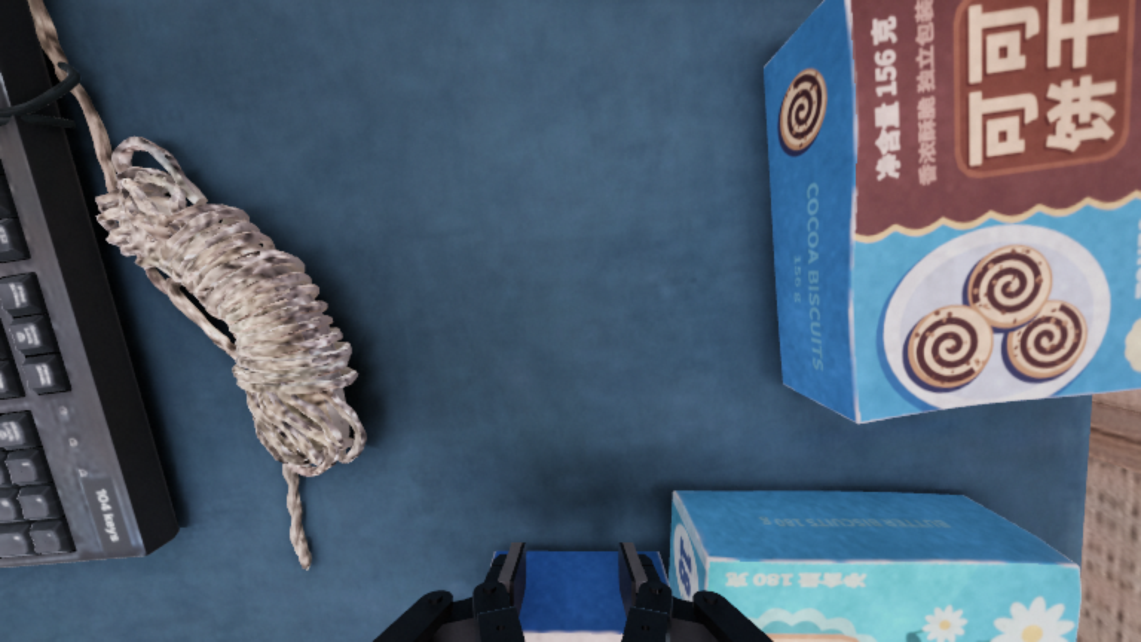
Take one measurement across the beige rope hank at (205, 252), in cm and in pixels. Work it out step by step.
Actual size: about 19.1 cm
Edges: (121, 142), (359, 453)
Size in the image = sqrt((359 - 121)^2 + (453 - 142)^2) = 392 px
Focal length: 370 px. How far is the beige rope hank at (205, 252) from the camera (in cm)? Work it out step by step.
Depth = focal length * actual size / size in the image = 370 * 19.1 / 392 = 18.0 cm
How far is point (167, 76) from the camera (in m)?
0.181
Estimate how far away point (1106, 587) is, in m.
0.397
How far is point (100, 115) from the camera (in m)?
0.183
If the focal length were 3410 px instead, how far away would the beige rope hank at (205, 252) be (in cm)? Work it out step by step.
Depth = focal length * actual size / size in the image = 3410 * 19.1 / 392 = 166.2 cm
